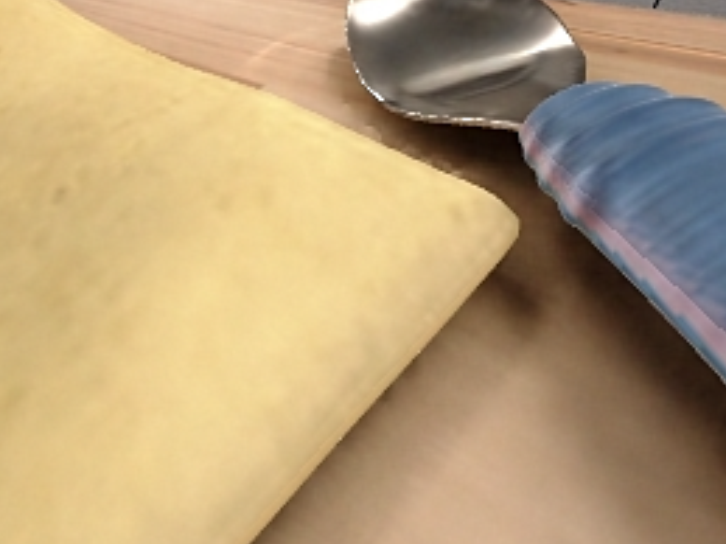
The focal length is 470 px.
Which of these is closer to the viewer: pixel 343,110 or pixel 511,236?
pixel 511,236
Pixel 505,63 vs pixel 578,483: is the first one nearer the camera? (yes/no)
no
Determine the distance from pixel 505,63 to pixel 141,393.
7.2cm
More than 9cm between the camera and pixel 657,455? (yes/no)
no
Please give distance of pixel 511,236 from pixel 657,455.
2.3cm
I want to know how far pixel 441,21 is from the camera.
8.6cm
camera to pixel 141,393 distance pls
3.5cm
